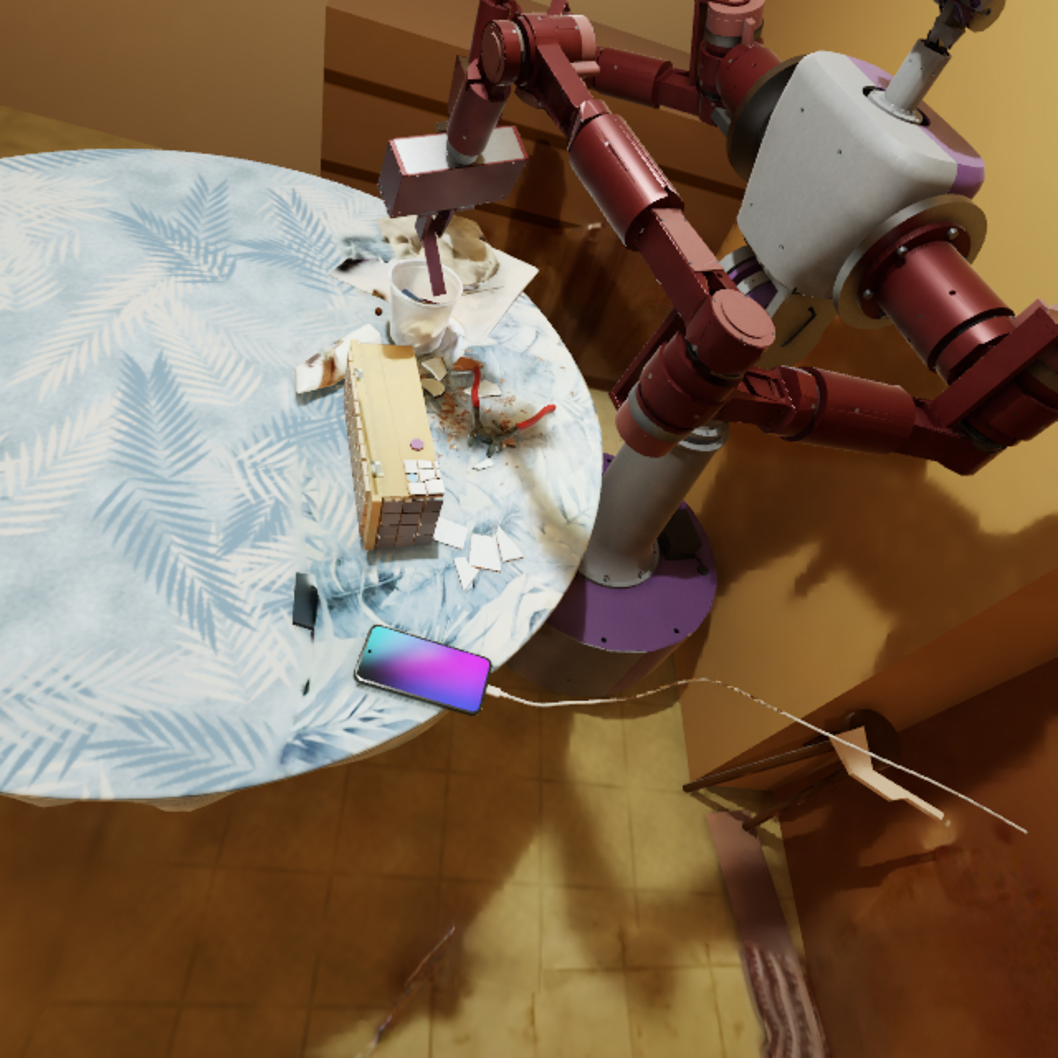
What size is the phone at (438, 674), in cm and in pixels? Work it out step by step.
True size ≈ 15.4 cm
Edges: (360, 651), (485, 689)
Size in the image = √((485 − 360)² + (689 − 651)²) = 131 px
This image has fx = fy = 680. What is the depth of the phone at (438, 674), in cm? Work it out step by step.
Distance from the camera = focal length × true size ÷ size in the image = 680 × 15.4 ÷ 131 = 79.9 cm
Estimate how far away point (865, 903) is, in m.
1.322
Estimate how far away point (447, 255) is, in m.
1.272
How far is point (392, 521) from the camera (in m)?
0.846
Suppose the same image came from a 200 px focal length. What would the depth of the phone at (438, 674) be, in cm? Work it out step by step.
Distance from the camera = focal length × true size ÷ size in the image = 200 × 15.4 ÷ 131 = 23.5 cm
